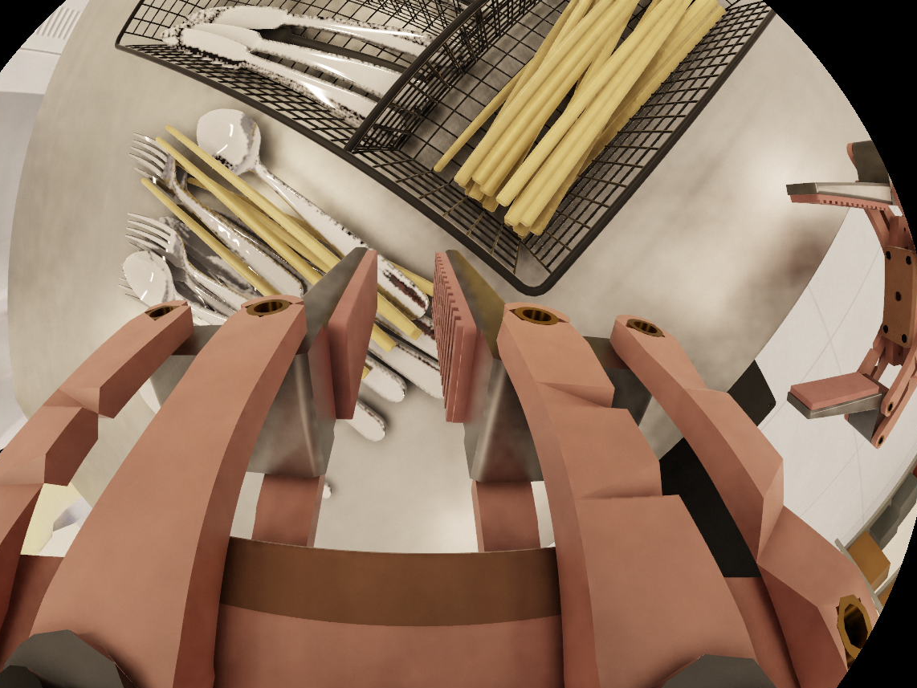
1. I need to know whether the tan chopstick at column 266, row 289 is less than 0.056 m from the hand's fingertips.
No
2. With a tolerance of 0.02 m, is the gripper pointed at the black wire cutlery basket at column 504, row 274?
No
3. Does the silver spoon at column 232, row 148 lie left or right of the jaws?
left
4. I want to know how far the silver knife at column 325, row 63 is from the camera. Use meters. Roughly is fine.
0.13
